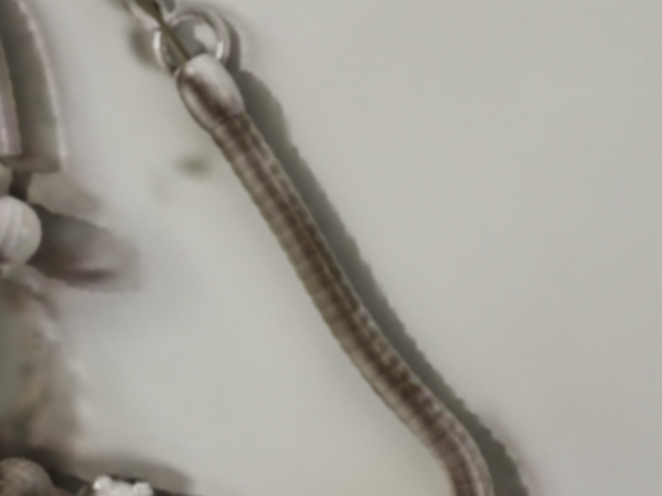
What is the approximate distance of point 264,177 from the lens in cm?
11.7

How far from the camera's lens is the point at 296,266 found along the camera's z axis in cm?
11.8

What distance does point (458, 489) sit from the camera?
117 mm

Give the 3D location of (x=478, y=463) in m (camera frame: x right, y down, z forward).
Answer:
(0.012, 0.017, 0.117)

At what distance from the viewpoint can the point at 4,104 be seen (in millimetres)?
118

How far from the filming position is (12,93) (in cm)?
12.0

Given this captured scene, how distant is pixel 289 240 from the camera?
11.7 cm

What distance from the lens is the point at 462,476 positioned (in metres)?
0.117

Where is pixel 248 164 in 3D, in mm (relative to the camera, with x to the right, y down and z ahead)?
(-7, -7, 117)

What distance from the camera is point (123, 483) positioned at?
4.64 inches

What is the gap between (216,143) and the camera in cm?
11.8
